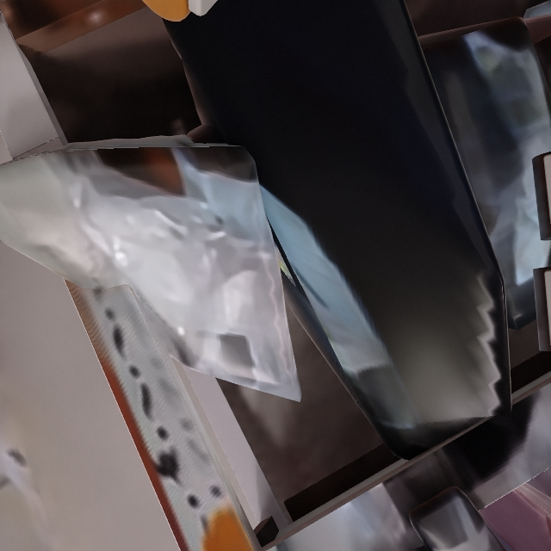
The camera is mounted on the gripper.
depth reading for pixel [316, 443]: 35.5 in
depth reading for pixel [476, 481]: 14.7 in
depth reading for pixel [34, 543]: 34.5 in
